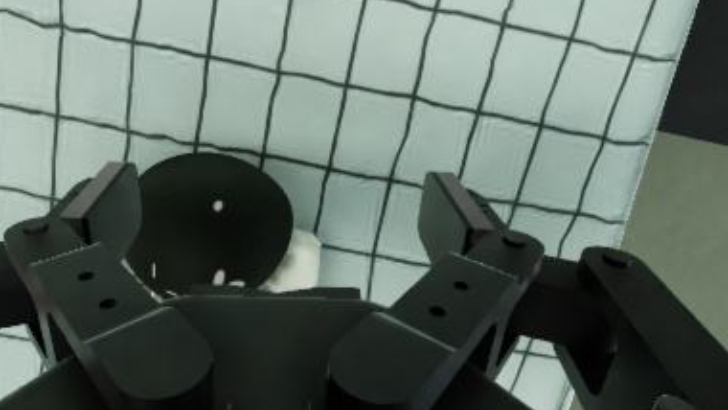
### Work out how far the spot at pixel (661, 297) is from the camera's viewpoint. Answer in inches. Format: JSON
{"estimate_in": 3.9}

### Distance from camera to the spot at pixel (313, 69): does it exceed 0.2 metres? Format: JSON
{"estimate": true}

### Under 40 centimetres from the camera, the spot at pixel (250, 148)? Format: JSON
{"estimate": true}

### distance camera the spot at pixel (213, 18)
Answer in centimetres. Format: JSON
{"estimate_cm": 24.2}

